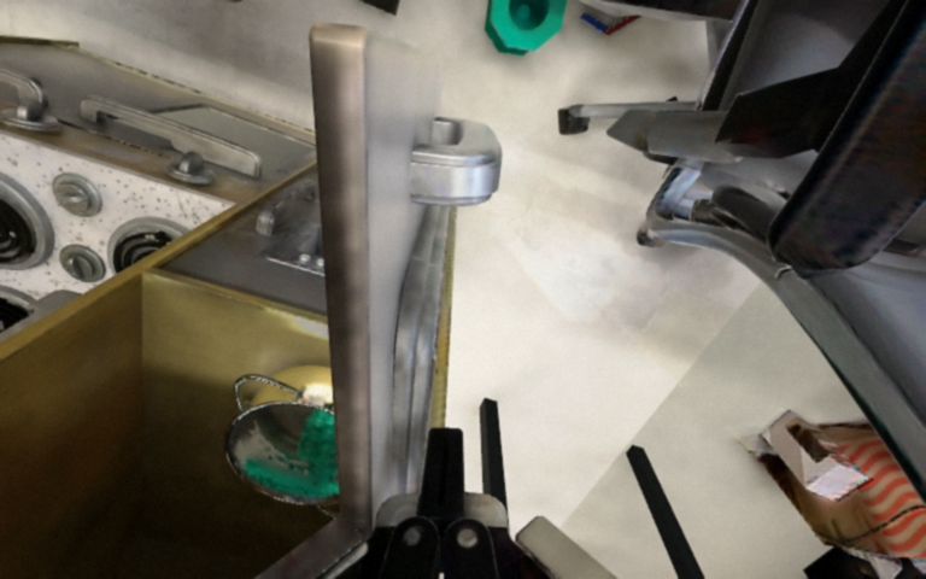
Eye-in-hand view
- how far away is the spot at 427,270 from the camera in this shot
- Approx. 15.9 centimeters
- Figure out the three-component gripper-frame offset to the spot at 857,191.
- Right 28.9 centimeters; up 6.2 centimeters; forward 18.8 centimeters
- To grab the spot at 188,308, do I steer left or right?
- Left
- Figure out if the end effector must move up or down in its own image frame to point at the spot at 427,270.
- Up
- Could you work out how far sideways the hand needs to shift to line up with the spot at 427,270?
- Left 0.8 centimeters
- how much further forward from the jaw tips to the spot at 188,308
- Approx. 21.8 centimeters
